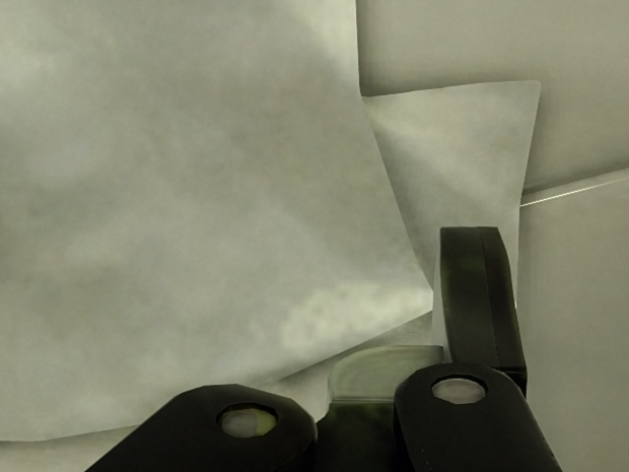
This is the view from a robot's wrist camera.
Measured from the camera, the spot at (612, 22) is 0.210 m away.
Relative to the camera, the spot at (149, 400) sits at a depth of 0.221 m.
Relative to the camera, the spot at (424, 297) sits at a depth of 0.219 m.
